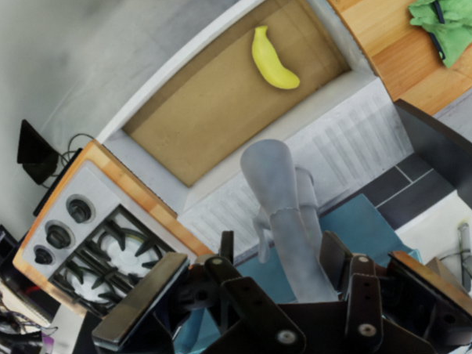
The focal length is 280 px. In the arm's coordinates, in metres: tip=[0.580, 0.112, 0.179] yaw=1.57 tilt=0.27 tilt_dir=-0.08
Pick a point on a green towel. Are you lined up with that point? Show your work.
Green towel: pixel (446, 9)
Where the gripper would land: (256, 121)
Gap right in the image ≈ 0.207 m
Gap up in the image ≈ 0.200 m
Image right, in the arm's axes = (cos(yaw), sin(yaw)) = (cos(1.57), sin(1.57)) = (0.001, 1.000)
Image up, in the arm's axes = (-sin(yaw), cos(yaw)) = (-1.000, 0.001)
Move = gap right × image right + gap up × image up = 0.207 × (0.001, 1.000) + 0.200 × (-1.000, 0.001) = (-0.200, 0.207) m
New position = tip + move = (0.580, 0.112) + (-0.200, 0.207) = (0.380, 0.319) m
Distance to move = √((-0.200)² + 0.207²) = 0.288 m
Lined up (within 0.02 m)? 0.288 ≥ 0.02, so no
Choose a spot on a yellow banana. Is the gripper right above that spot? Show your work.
Yellow banana: pixel (282, 81)
Where the gripper would land: (256, 121)
Gap right in the image ≈ 0.030 m
Gap up in the image ≈ 0.068 m
Image right, in the arm's axes = (cos(yaw), sin(yaw)) = (cos(1.57), sin(1.57)) = (0.001, 1.000)
Image up, in the arm's axes = (-sin(yaw), cos(yaw)) = (-1.000, 0.001)
Move = gap right × image right + gap up × image up = 0.030 × (0.001, 1.000) + 0.068 × (-1.000, 0.001) = (-0.068, 0.030) m
New position = tip + move = (0.580, 0.112) + (-0.068, 0.030) = (0.512, 0.142) m
Distance to move = √((-0.068)² + 0.030²) = 0.074 m
Lined up (within 0.02 m)? 0.074 ≥ 0.02, so no
